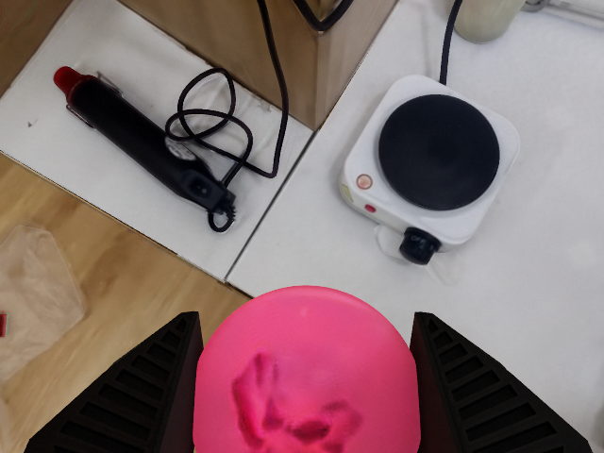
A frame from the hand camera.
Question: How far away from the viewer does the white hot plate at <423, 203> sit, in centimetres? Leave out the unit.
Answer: 42.6

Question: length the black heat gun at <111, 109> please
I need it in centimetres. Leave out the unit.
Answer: 22.5

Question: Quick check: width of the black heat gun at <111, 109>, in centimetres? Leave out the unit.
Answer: 4.0

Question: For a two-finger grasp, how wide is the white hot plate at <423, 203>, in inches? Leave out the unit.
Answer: 5.1

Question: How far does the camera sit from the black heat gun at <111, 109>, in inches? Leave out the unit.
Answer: 18.6

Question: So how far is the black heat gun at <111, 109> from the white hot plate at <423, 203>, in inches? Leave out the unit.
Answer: 11.8

